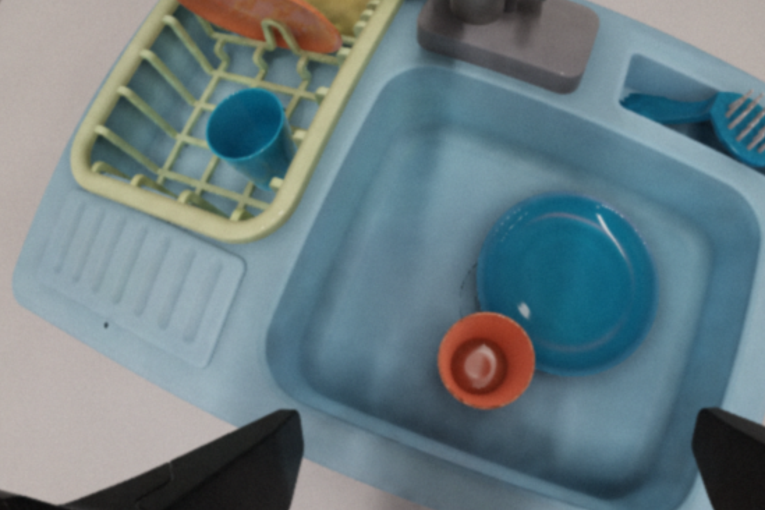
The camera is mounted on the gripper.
Approach-axis distance from fingertips to the orange cup seen at (480,357), please. I need it in cm.
Answer: 15
Estimate how much forward motion is left before the fingertips come level with the blue toy dish brush. I need it in cm.
Answer: 15
I'm trying to aim at the orange dish seen at (243,9) — tell me the sideways and up/down shift. I need it in cm. Positive means right and up.
Answer: -13, 15
Please give the horizontal and the vertical move that line up the jaws with the blue toy dish brush. I need it in cm. Count right and up as positive.
Answer: 13, 9
Lateral shift needed to align the end effector with the blue plate seen at (591,317)? I need it in cm. Use signs: + is right.
Answer: 6
